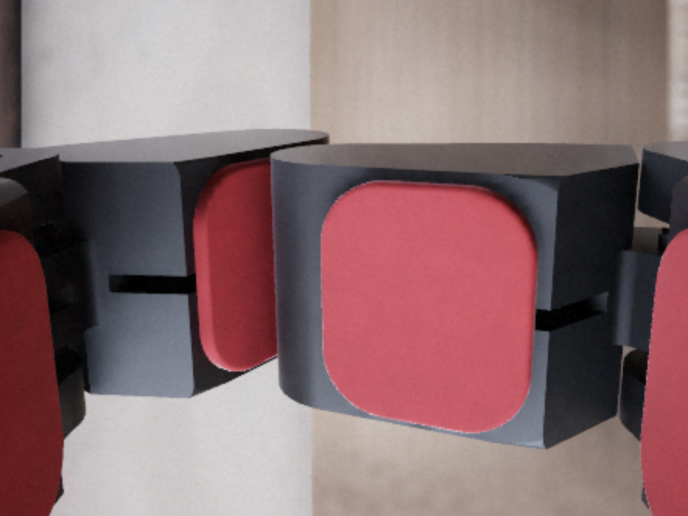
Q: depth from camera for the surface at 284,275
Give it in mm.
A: 117 mm
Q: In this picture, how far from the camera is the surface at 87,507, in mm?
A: 270 mm
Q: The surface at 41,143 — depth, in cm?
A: 27.7 cm
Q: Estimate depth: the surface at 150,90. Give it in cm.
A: 25.9 cm
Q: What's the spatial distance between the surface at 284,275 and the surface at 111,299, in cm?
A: 2.7 cm
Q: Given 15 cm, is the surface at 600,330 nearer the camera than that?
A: yes
